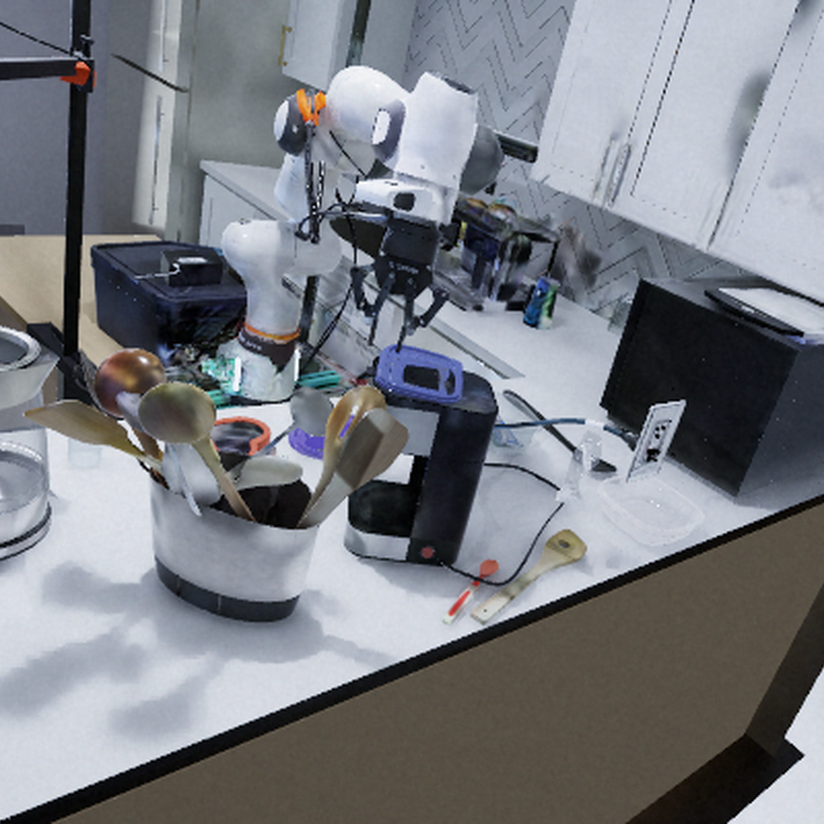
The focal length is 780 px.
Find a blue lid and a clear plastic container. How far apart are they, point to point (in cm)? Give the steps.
Blue lid: at (384, 380), depth ~ 99.5 cm
Clear plastic container: at (621, 499), depth ~ 142.1 cm
Offset in the image plane ~ 42.0 cm
Depth offset = 142.1 - 99.5 = 42.6 cm
Total distance = sqrt(offset in the image plane**2 + depth offset**2) = sqrt(42.0**2 + 42.6**2) = 59.8 cm
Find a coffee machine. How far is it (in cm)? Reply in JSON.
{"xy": [441, 495], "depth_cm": 104.9}
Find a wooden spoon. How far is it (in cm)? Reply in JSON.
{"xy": [342, 410], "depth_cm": 86.3}
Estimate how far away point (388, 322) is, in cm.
227.9
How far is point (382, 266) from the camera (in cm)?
102.5
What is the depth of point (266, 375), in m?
1.71
